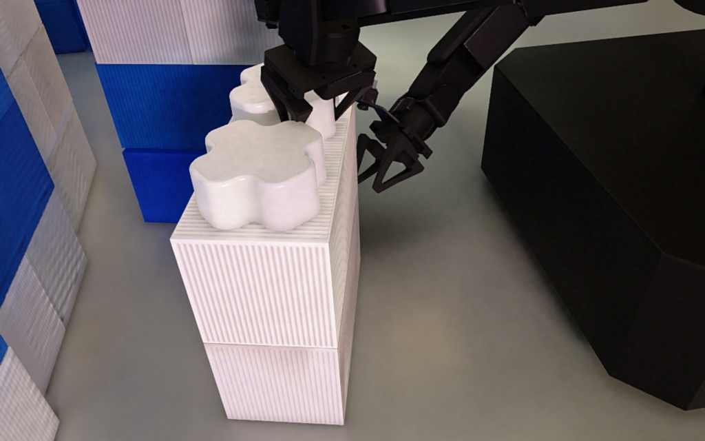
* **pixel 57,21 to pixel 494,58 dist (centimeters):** 135.8
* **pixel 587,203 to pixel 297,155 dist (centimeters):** 39.2
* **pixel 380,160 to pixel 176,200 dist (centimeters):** 37.2
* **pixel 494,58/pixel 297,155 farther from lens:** pixel 494,58
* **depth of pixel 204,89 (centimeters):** 85.0
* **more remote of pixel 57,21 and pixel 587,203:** pixel 57,21
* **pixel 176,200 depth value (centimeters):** 97.8
